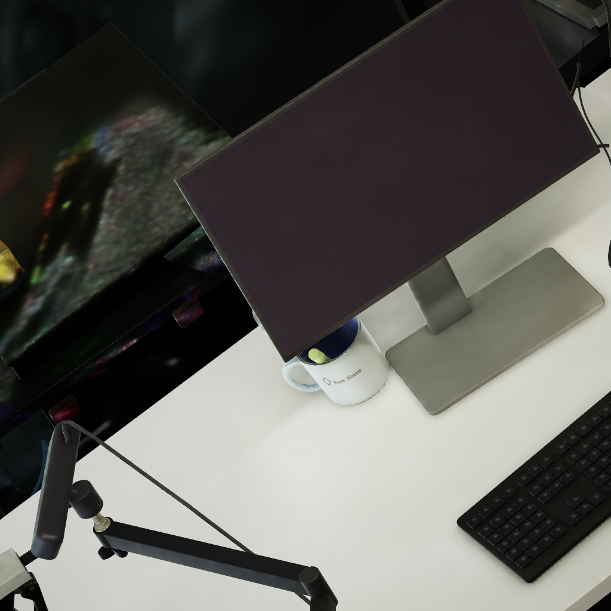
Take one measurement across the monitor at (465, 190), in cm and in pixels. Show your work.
Real span: about 49.6 cm
Edges: (261, 324), (581, 115)
Apparent span = sqrt((581 - 261)^2 + (324 - 115)^2) = 382 px
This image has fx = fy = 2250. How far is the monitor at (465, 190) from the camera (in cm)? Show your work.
Distance = focal length * real span / apparent span = 2250 * 49.6 / 382 = 292.1 cm
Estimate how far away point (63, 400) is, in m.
3.44
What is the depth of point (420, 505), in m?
2.88
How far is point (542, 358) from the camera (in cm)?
299.5
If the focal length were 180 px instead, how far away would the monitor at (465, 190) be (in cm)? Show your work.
Distance = focal length * real span / apparent span = 180 * 49.6 / 382 = 23.4 cm
